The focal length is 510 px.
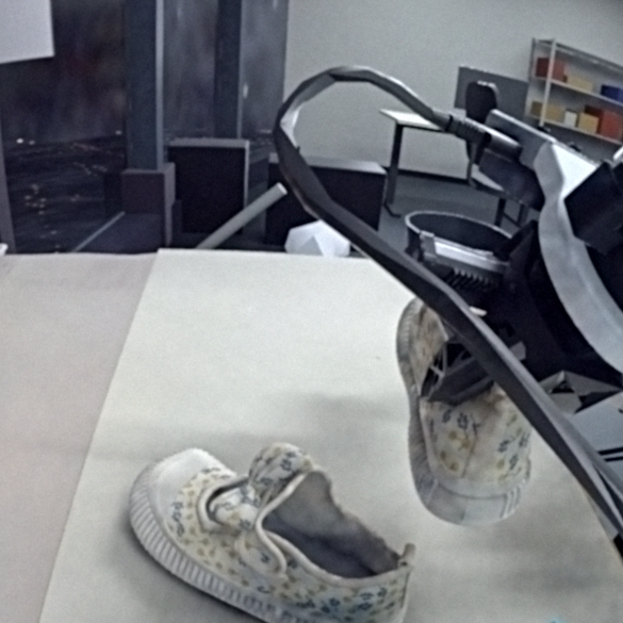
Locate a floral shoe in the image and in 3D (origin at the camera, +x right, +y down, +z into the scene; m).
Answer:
[340,571], at (0.020, 0.150, 0.271)

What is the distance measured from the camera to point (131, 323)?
1.732ft

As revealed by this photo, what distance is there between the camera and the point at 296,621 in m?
0.24

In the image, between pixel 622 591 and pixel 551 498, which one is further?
pixel 551 498

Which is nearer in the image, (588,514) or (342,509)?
(342,509)

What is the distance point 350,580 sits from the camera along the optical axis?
0.22 meters

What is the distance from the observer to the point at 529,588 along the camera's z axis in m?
0.29

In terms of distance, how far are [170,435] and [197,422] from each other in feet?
0.09

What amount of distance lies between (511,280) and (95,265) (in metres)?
0.61

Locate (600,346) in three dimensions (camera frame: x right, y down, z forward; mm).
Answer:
(85, 7, 134)

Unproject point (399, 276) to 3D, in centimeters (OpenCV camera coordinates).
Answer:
(1.7, -0.7, 9.6)

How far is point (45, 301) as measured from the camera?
1.820 ft

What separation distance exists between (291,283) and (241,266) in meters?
0.08

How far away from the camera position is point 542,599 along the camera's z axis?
0.28 metres

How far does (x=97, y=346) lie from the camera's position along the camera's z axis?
481 millimetres

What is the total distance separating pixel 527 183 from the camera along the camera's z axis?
181 mm

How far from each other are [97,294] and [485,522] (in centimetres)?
51.5
